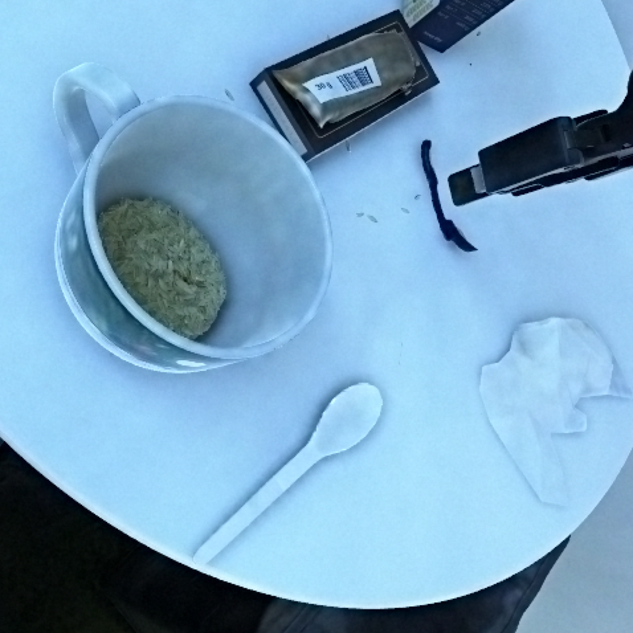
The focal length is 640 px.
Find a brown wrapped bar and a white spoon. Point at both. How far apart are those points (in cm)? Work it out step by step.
Brown wrapped bar: pixel (338, 92), depth ≈ 40.6 cm
White spoon: pixel (339, 420), depth ≈ 39.9 cm
Offset in the image plane ≈ 20.6 cm
Depth offset = 40.6 − 39.9 = 0.7 cm
Total distance = √(offset in the image plane² + depth offset²) = √(20.6² + 0.7²) = 20.6 cm
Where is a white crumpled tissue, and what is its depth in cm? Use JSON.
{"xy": [519, 389], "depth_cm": 49.2}
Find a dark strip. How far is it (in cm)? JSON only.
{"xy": [453, 235], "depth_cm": 48.7}
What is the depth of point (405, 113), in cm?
49.6
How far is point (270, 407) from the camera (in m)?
0.377
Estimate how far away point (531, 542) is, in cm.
47.2
